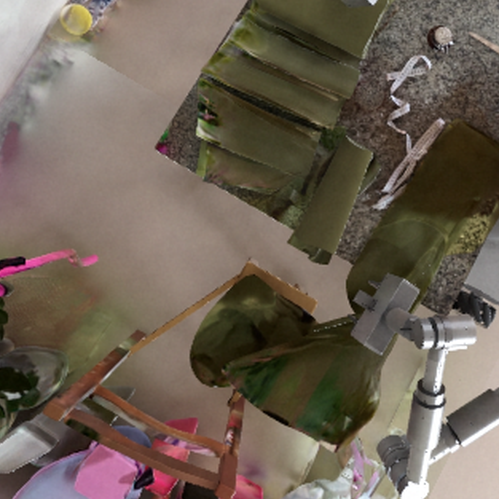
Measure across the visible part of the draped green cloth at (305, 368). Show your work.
Physical span ≈ 53.9 cm
Edge pixels: (200, 325), (379, 398)
Span in the image = √((379 − 200)² + (398 − 325)²) = 193 px
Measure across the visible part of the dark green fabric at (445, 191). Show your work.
Physical span ≈ 25.8 cm
Edge pixels: (416, 171), (495, 224)
Span in the image = √((495 − 416)² + (224 − 171)²) = 95 px
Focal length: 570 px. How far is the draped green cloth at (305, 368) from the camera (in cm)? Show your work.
Depth = focal length × physical span ÷ span in the image = 570 × 53.9 ÷ 193 = 159.2 cm
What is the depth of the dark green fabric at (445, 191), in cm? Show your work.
Depth = focal length × physical span ÷ span in the image = 570 × 25.8 ÷ 95 = 154.8 cm
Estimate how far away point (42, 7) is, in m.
2.037
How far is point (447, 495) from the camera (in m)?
2.185
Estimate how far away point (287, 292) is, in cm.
172.7
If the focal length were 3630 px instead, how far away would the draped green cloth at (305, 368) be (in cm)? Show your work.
Depth = focal length × physical span ÷ span in the image = 3630 × 53.9 ÷ 193 = 1013.8 cm
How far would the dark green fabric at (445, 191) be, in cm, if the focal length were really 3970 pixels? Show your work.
Depth = focal length × physical span ÷ span in the image = 3970 × 25.8 ÷ 95 = 1078.2 cm
